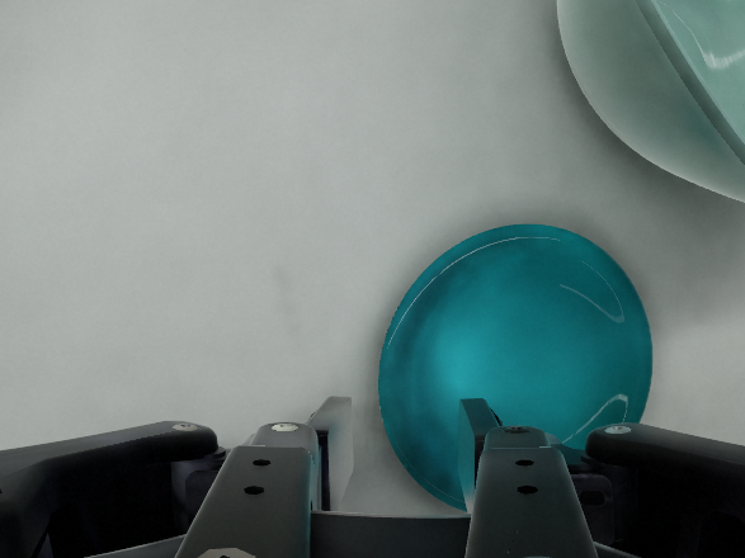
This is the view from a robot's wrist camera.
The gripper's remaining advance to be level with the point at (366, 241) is 2 cm.
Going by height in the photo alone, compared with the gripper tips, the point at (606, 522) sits lower.
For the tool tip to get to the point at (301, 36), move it 4 cm left, 12 cm up and 1 cm forward.
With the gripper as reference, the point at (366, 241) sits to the left.
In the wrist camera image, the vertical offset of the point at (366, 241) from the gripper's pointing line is 6 cm up.
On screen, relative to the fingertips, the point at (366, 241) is higher.
